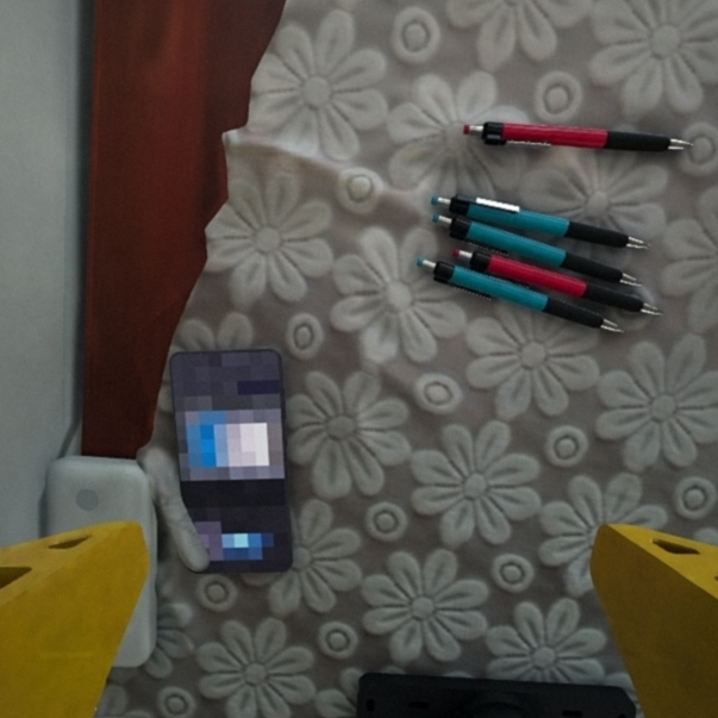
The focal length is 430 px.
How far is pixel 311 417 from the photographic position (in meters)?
0.302

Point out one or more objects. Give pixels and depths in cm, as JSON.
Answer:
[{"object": "black phone", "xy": [242, 445], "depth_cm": 30.0}]

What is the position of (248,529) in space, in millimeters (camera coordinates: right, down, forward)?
(-78, 121, 306)

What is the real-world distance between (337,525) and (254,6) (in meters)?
0.347

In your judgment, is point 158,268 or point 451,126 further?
point 158,268

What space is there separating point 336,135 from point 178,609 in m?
0.350

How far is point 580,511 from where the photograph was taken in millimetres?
304

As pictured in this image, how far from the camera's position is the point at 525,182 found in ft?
0.924

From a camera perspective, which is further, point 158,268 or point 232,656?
point 232,656

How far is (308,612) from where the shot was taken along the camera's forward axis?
0.319 m

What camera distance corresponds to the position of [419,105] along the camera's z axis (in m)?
0.279

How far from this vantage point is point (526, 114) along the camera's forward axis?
0.907ft

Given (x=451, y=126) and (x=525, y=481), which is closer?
(x=451, y=126)

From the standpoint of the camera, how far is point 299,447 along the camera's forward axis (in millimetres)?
305

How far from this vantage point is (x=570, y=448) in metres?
0.299

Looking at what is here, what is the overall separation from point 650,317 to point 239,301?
10.81 inches

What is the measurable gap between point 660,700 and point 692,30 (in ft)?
1.183

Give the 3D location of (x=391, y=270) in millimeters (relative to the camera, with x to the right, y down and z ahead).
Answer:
(21, -59, 290)
